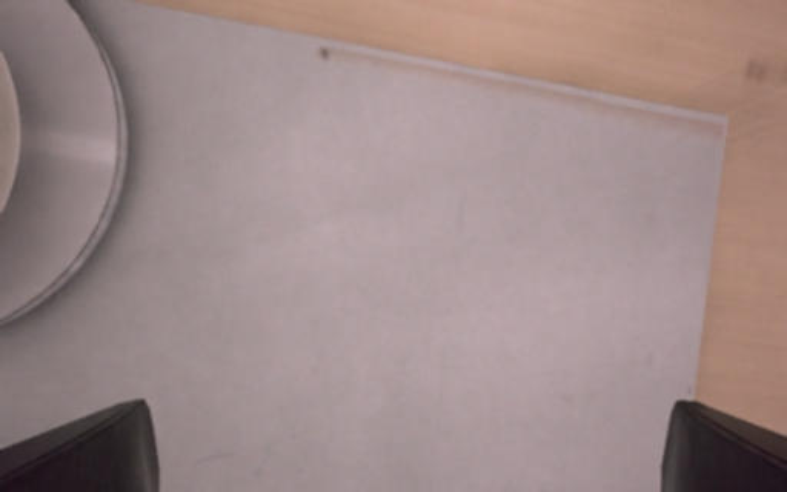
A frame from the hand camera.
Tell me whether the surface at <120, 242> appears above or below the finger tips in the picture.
above
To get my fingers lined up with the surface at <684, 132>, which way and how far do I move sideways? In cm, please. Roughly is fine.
14 to the right
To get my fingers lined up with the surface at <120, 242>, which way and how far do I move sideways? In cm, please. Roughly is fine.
12 to the left
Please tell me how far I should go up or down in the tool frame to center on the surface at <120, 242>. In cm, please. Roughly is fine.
4 down
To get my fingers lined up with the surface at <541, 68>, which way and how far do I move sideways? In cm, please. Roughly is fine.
7 to the right
